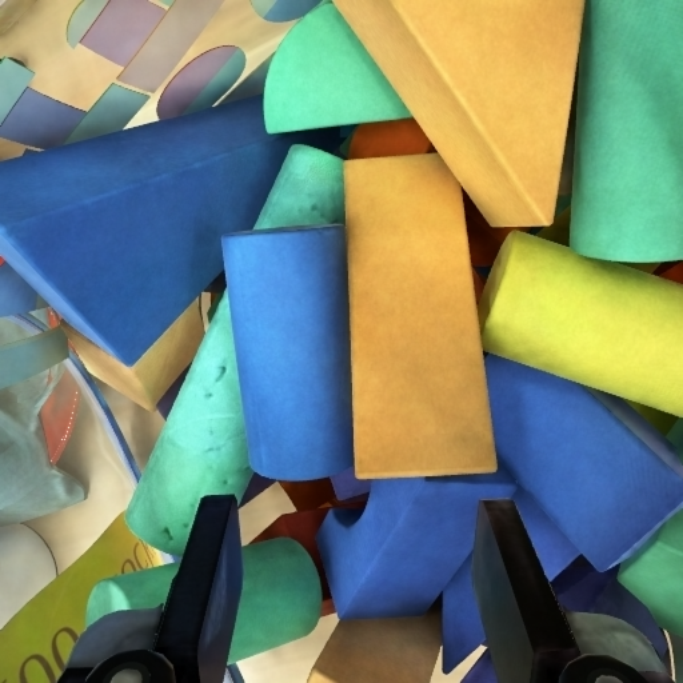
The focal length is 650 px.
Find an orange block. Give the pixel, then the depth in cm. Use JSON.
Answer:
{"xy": [404, 298], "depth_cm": 19.0}

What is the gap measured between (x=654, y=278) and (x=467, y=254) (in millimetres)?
55

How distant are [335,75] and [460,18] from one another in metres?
0.059

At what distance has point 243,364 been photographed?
0.200 m

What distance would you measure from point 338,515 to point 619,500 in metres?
0.103

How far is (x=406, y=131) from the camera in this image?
0.221 m

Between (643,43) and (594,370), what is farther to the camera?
(594,370)

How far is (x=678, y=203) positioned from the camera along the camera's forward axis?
0.170 metres

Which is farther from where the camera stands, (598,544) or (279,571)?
(279,571)

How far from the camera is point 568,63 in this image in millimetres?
168

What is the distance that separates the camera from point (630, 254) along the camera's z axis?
177 millimetres

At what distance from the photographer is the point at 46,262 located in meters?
0.181

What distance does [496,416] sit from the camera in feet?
0.740

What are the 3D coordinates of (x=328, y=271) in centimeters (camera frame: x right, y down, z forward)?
(-0.4, -2.1, 19.1)

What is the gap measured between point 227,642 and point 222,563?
0.016 meters

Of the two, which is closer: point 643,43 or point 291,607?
point 643,43

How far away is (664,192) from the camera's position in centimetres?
16.9

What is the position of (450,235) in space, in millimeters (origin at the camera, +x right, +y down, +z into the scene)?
(33, -32, 197)
